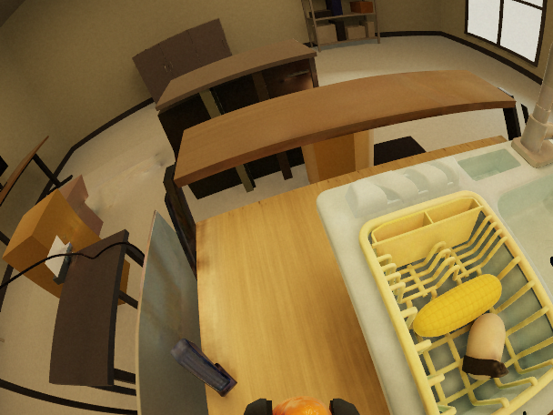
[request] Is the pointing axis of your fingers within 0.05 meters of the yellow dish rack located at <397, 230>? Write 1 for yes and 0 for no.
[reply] 0
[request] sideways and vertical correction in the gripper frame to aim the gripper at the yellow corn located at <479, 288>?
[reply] The gripper should go 0.149 meters to the right and 0.029 meters up.
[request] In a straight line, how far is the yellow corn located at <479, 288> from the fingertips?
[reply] Something like 0.167 meters.
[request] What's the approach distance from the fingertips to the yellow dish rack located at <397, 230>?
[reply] 0.119 meters from the fingertips.
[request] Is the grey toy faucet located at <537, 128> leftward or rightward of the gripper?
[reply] That's right.
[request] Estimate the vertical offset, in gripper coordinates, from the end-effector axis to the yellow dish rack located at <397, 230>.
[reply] The TCP, moving up or down in the gripper frame to center on the yellow dish rack located at <397, 230>, needs to go 0.069 meters up.
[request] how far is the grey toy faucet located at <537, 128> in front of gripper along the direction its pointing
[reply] Close to 0.117 meters.
